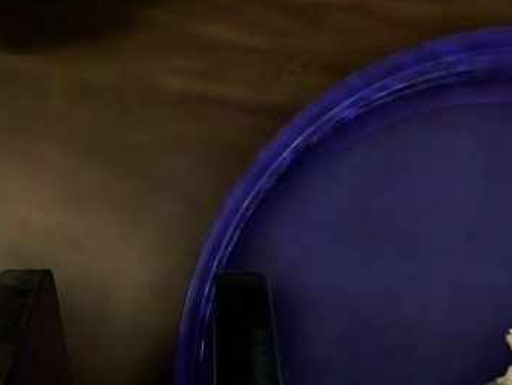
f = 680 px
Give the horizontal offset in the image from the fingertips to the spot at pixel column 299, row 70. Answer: Right by 2.3 cm.
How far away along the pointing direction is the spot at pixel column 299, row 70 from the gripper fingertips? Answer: 3.5 cm.
